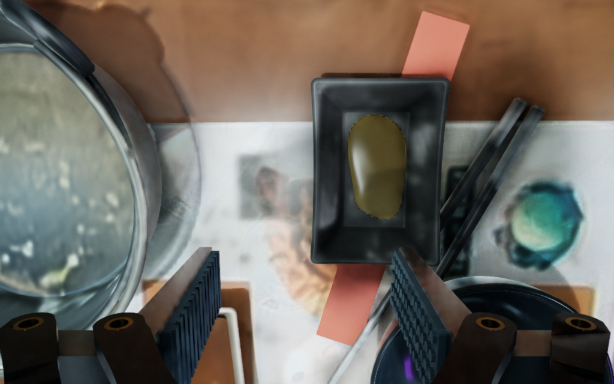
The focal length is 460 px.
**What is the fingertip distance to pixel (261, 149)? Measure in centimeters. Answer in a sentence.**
The gap from the gripper tips to pixel (261, 149) is around 10.5 centimeters.

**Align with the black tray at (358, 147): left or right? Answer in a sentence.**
To center on the black tray at (358, 147), the arm must translate right.

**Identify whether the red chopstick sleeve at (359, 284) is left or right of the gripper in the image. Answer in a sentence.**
To center on the red chopstick sleeve at (359, 284), the arm must translate right.

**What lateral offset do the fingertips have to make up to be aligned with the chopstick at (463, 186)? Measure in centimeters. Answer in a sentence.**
The side offset from the fingertips to the chopstick at (463, 186) works out to 8.6 centimeters right.

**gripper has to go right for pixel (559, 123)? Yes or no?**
yes

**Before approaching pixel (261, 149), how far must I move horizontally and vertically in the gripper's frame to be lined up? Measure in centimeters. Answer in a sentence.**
To center pixel (261, 149) on the tool axis, the gripper moves 2.5 centimeters left and 3.6 centimeters up.

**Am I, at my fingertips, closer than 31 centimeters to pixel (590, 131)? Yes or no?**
yes

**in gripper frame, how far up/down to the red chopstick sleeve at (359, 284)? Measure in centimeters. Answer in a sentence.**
For the arm to point straight at the red chopstick sleeve at (359, 284), its up/down shift in the gripper frame is 4.2 centimeters down.

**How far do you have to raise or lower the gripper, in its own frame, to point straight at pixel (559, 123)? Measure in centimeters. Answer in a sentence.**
The gripper's vertical error to pixel (559, 123), expressed in its own frame, is 5.1 centimeters up.

